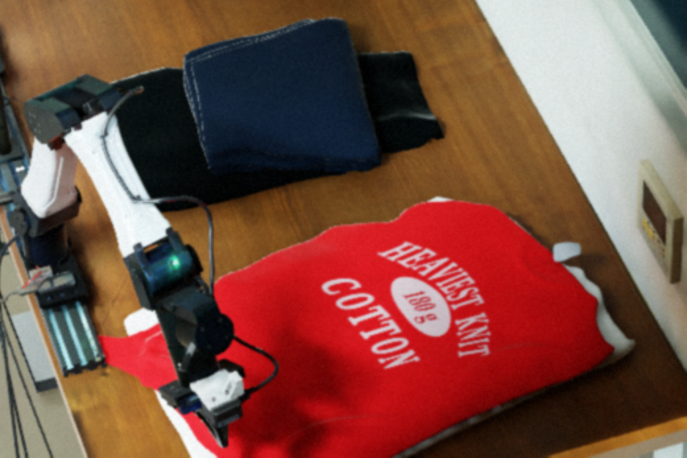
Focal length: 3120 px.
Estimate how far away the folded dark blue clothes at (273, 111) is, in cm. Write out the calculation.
True size ≈ 25.2 cm
Edge pixels: (198, 131), (363, 88)
Size in pixels = √((363 − 198)² + (131 − 88)²) = 171 px
Distance = focal length × true size ÷ size in pixels = 3120 × 25.2 ÷ 171 = 459.8 cm
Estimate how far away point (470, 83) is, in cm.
466.7
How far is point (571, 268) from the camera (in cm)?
433.8
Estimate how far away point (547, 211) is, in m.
4.45
